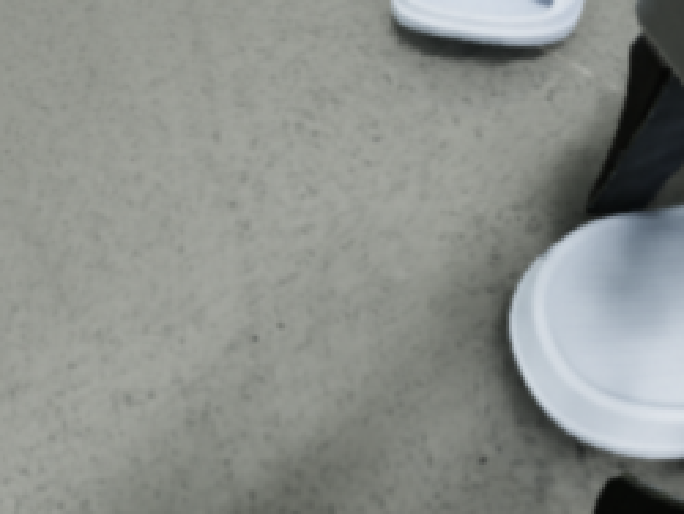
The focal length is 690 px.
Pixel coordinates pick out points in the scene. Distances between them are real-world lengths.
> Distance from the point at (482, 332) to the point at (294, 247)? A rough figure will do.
Approximately 3 inches
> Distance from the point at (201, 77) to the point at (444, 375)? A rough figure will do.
Approximately 7 inches
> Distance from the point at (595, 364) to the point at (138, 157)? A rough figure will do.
Approximately 8 inches
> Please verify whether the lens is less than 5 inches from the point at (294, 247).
No
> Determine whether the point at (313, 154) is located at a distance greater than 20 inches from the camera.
No
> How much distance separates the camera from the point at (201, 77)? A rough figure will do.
Approximately 13 inches
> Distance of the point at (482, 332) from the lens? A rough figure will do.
Approximately 10 inches
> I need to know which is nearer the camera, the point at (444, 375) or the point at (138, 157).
The point at (444, 375)
